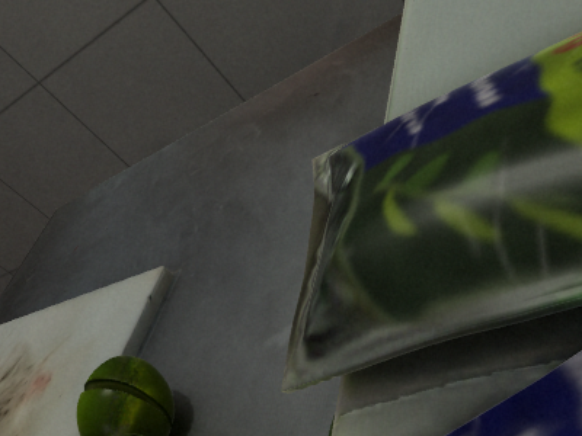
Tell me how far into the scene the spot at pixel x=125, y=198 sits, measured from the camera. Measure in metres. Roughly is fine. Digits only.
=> 0.66
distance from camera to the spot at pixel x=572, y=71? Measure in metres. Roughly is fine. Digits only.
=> 0.13
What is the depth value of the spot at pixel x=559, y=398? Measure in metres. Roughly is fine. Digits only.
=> 0.09
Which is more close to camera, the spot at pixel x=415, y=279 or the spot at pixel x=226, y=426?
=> spot at pixel x=415, y=279
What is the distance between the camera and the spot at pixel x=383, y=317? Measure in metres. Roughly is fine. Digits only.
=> 0.13
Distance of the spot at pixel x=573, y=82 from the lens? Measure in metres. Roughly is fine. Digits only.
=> 0.13
